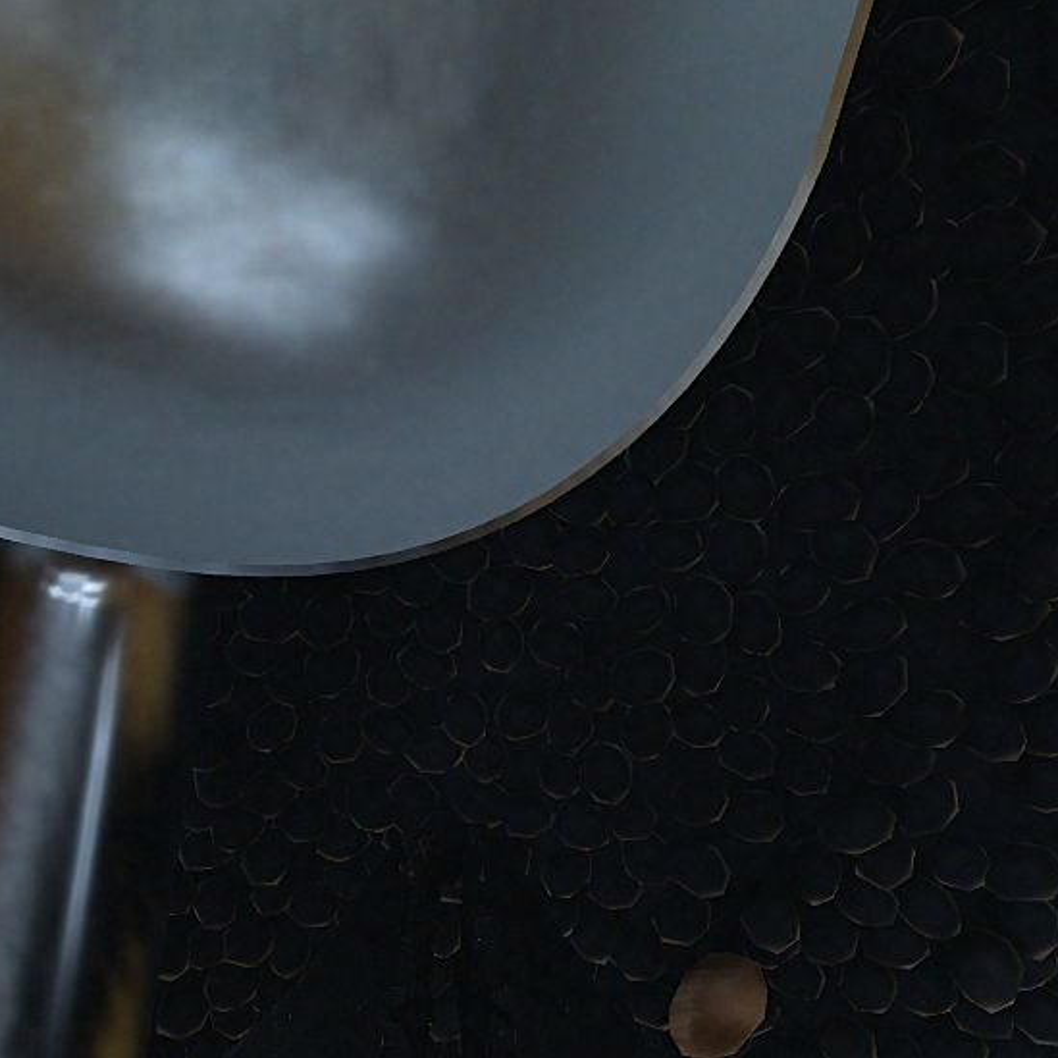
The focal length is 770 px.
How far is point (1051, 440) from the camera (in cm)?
9.0
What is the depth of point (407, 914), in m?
0.07
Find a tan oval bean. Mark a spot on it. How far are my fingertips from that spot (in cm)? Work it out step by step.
Where the fingertips would meet: at (447, 869), depth ≈ 9.8 cm
Tan oval bean: at (704, 1006), depth ≈ 10.6 cm
Forward = object depth − fingertip depth = 10.6 − 9.8 = 0.8 cm
Right of the fingertips ≈ 3.5 cm
Down from the fingertips ≈ 2.1 cm
Total distance = √(forward² + right² + down²) = √(0.8² + 3.5² + 2.1²) = 4.2 cm
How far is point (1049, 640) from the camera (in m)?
0.10
